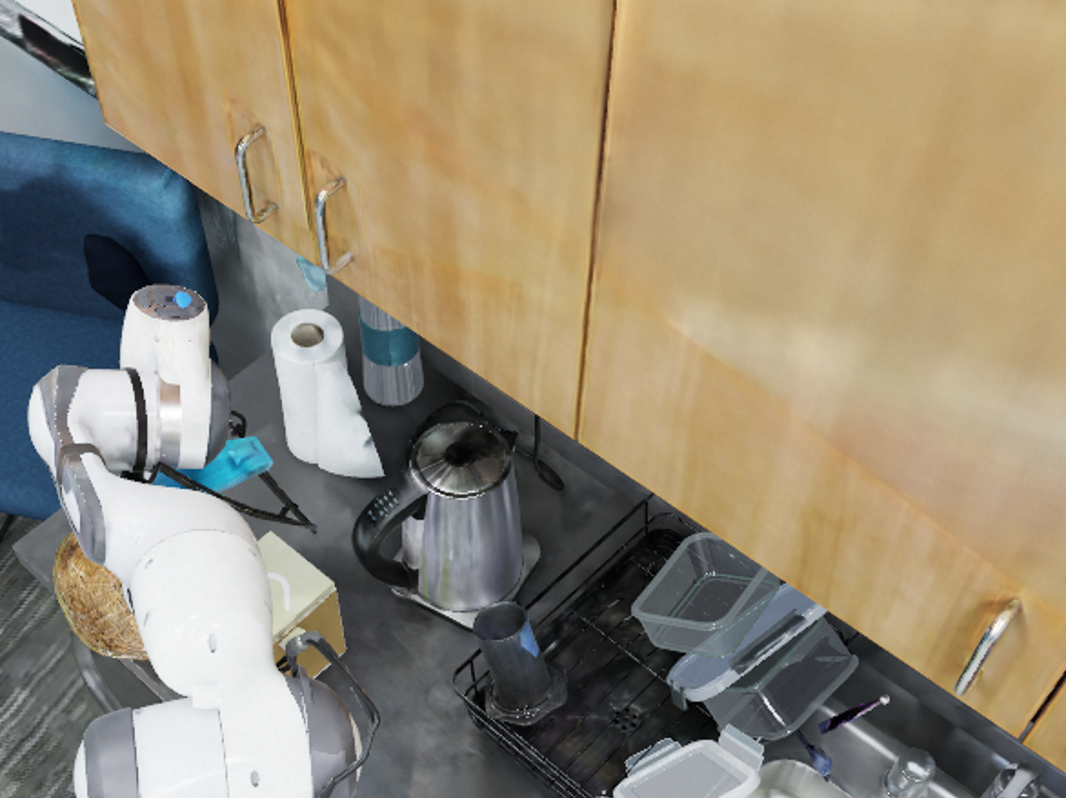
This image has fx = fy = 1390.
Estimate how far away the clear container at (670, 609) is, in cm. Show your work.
True span: about 13.2 cm
Edge pixels: (660, 570), (747, 633)
Span in pixels = sqrt((747 - 660)^2 + (633 - 570)^2) = 107 px
Distance from the camera = focal length * true span / span in pixels = 1390 * 13.2 / 107 = 171.5 cm
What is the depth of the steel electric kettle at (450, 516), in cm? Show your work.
True span: about 19.8 cm
Edge pixels: (358, 516), (519, 516)
Span in pixels = 519 - 358 = 161 px
Distance from the camera = focal length * true span / span in pixels = 1390 * 19.8 / 161 = 170.9 cm
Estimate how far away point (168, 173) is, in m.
2.367
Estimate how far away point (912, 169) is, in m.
0.830
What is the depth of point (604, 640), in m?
1.715
